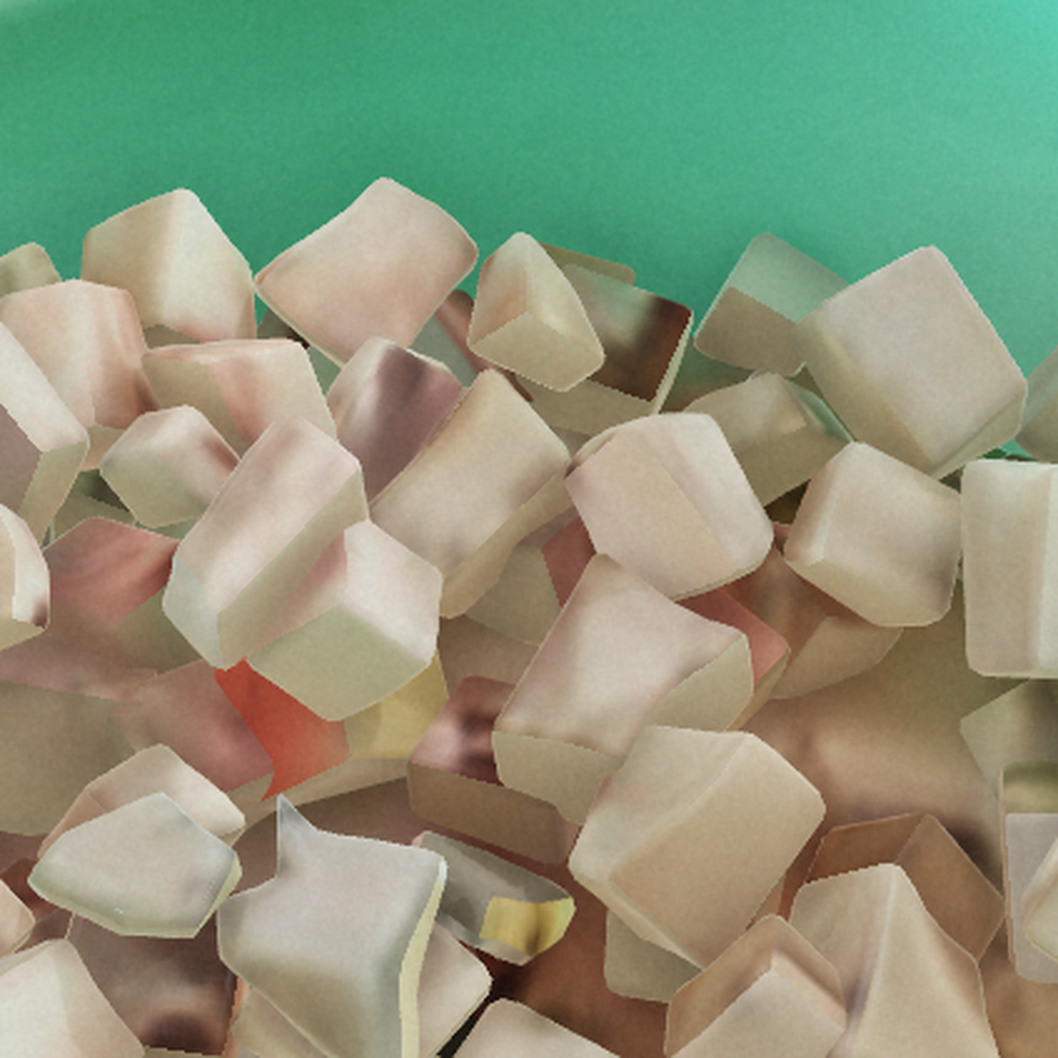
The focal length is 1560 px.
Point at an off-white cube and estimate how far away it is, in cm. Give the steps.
Position in the image: (897, 360)
Edge pixels: (841, 418), (991, 324)
Size in pixels = √((991 - 841)² + (418 - 324)²) = 177 px
Actual size ≈ 2.5 cm
Depth = focal length × actual size / size in pixels = 1560 × 2.5 / 177 = 22.0 cm
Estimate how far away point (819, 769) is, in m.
0.214
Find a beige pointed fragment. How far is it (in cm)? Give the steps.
Position in the image: (348, 899)
Edge pixels: (299, 1029), (371, 838)
Size in pixels = √((371 - 299)² + (1029 - 838)²) = 204 px
Actual size ≈ 2.2 cm
Depth = focal length × actual size / size in pixels = 1560 × 2.2 / 204 = 16.8 cm
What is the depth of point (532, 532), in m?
0.223
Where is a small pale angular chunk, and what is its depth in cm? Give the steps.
Position in the image: (143, 839)
Edge pixels: (97, 922), (186, 813)
Size in pixels = √((186 - 97)² + (922 - 813)²) = 141 px
Actual size ≈ 1.5 cm
Depth = focal length × actual size / size in pixels = 1560 × 1.5 / 141 = 16.6 cm
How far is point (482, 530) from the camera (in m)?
0.214
